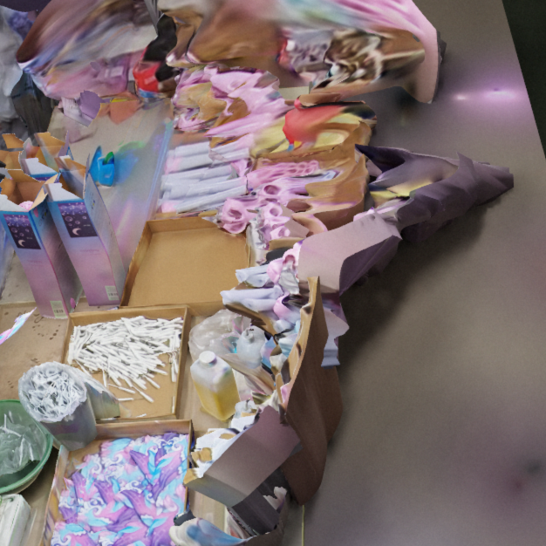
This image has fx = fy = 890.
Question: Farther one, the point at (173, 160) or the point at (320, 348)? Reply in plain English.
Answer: Comparing how far the point at (173, 160) and the point at (320, 348) are from the camera, the farther is the point at (173, 160).

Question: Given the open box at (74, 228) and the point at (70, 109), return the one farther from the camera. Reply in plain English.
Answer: Depth comparison of the open box at (74, 228) and the point at (70, 109): the farther is the point at (70, 109).

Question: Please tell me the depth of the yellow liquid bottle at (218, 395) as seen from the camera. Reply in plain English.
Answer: Relative to the camera, the yellow liquid bottle at (218, 395) sits at a depth of 2.19m.

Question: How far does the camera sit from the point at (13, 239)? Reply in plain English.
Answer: The camera sees the point at (13, 239) at a depth of 2.40m.

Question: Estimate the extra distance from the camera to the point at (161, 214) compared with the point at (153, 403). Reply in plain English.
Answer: The point at (161, 214) sits deeper in the scene than the point at (153, 403), by 0.52m.

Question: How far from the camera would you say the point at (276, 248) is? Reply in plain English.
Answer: Along the camera's viewing axis, the point at (276, 248) is 2.36m out.

